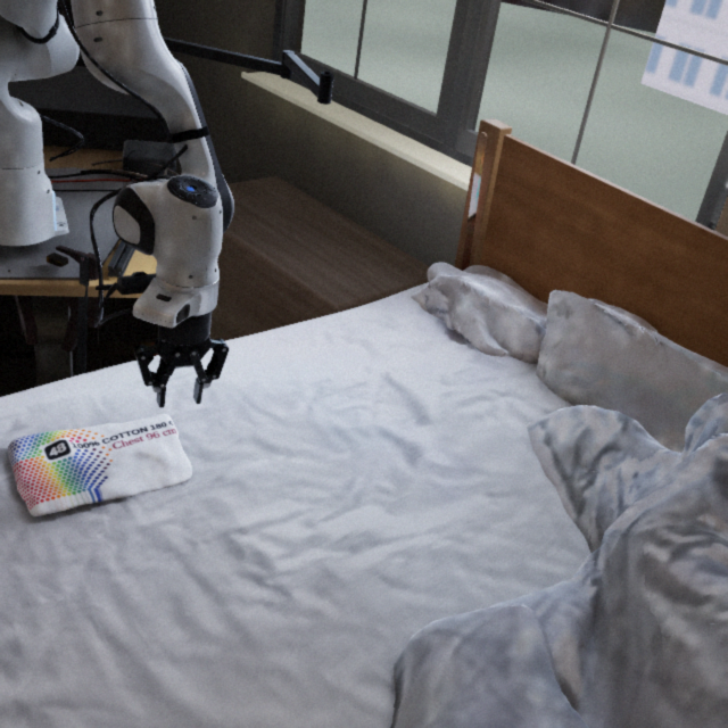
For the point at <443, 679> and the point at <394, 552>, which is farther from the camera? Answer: the point at <394, 552>
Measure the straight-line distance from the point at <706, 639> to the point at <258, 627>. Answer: 534 mm
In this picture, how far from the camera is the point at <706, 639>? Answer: 960 mm
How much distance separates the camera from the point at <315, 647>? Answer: 1149 mm
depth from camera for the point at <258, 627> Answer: 1160 mm
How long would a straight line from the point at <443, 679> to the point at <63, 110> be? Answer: 1596 mm
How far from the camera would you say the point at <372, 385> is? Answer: 1679 mm
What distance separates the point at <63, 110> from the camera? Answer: 2075 mm
